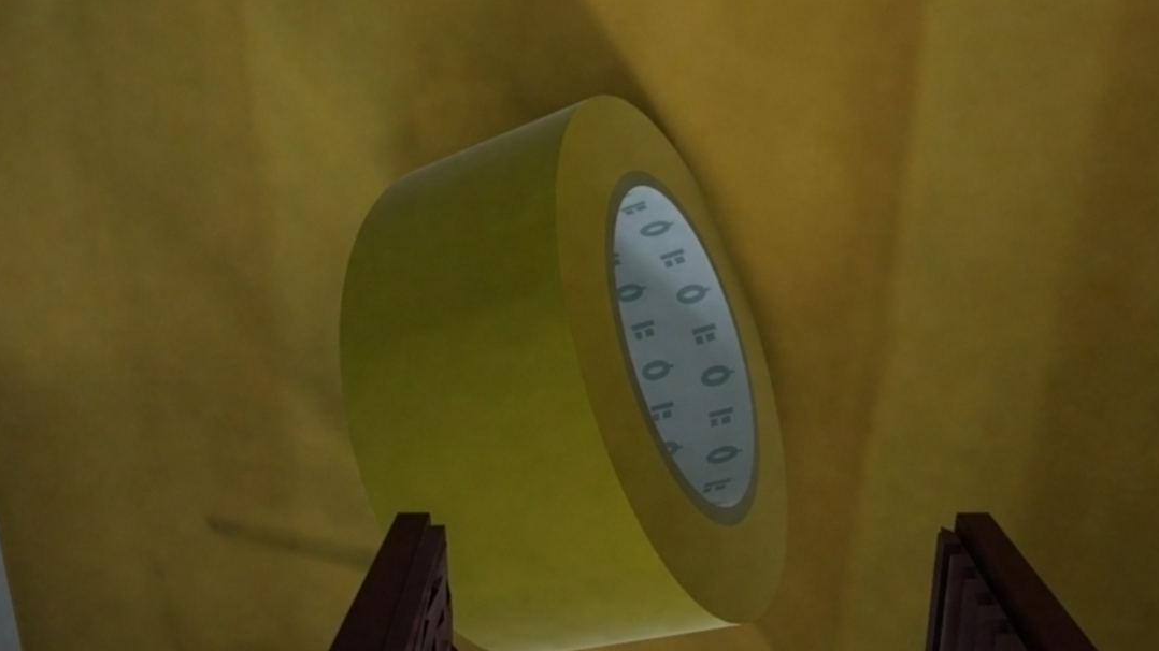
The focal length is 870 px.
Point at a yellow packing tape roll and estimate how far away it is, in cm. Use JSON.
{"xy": [562, 496], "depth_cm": 15.3}
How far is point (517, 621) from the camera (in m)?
0.171
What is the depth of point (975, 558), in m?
0.097
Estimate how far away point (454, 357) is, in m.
0.160
